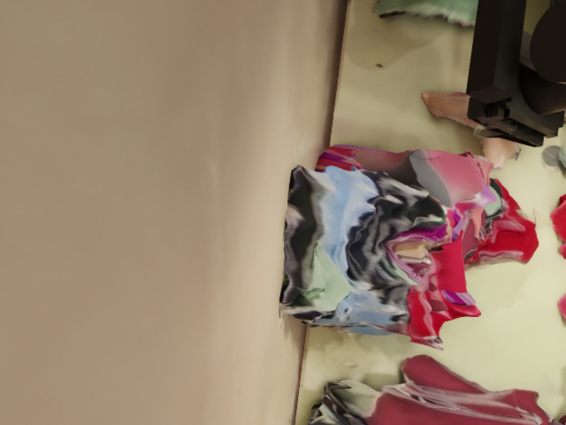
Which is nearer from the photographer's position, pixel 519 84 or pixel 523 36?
pixel 523 36

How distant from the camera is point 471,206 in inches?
17.69

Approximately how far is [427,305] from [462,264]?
60mm

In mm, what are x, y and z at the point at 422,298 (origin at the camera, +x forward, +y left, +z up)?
(441, -140, -87)

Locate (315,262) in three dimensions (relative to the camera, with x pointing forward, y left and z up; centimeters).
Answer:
(45.1, -3.3, -5.1)

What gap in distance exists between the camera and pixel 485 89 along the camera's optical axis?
0.336m

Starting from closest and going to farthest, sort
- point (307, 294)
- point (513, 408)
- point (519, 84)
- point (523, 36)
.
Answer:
point (523, 36) → point (519, 84) → point (307, 294) → point (513, 408)

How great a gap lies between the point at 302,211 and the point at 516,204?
0.275 metres

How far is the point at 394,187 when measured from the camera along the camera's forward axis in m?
0.451

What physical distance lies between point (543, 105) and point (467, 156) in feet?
0.292

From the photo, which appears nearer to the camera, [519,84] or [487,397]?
[519,84]

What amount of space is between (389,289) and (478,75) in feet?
0.721

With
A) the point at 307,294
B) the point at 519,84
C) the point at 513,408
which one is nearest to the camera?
the point at 519,84

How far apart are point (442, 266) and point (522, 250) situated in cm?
14.1

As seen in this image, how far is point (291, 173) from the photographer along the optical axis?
46.0 centimetres

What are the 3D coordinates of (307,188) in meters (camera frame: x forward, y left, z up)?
(0.454, -0.025, 0.025)

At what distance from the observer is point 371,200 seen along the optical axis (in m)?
0.447

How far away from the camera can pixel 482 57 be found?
0.342 meters

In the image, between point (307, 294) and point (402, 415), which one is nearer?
point (307, 294)

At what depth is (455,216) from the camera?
0.456m

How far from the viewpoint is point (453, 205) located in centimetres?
45.1

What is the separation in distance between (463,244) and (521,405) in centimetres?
19.5

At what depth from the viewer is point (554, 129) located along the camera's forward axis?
41.1 cm
